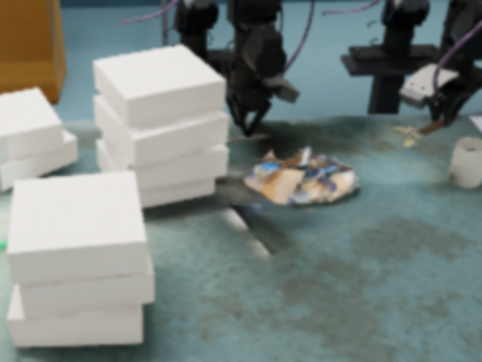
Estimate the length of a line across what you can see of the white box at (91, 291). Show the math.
True span ≈ 16.8 cm
Opposite edges: (23, 310), (154, 274)
Span in the image = √((154 − 23)² + (310 − 274)²) = 136 px
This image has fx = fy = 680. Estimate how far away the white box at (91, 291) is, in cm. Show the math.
Distance from the camera = focal length × true span ÷ span in the image = 680 × 16.8 ÷ 136 = 84.0 cm
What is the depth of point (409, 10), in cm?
142.6
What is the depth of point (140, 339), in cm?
87.4
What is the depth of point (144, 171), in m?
1.07
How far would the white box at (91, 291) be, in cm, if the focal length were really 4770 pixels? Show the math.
Distance from the camera = focal length × true span ÷ span in the image = 4770 × 16.8 ÷ 136 = 589.2 cm
